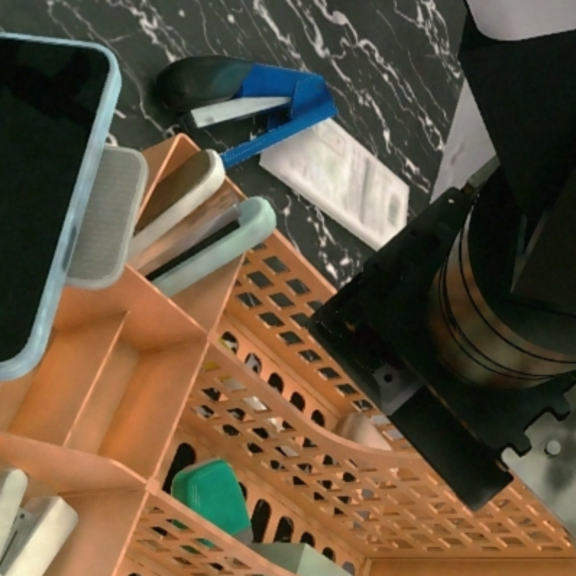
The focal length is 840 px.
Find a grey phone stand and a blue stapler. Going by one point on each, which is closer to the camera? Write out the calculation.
Grey phone stand: pixel (123, 165), depth ~ 34.5 cm
Blue stapler: pixel (242, 86), depth ~ 54.9 cm
Comparison: 34.5 < 54.9
Closer: grey phone stand
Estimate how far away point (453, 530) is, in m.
0.518
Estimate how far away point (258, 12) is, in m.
0.621
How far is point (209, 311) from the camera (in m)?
0.420
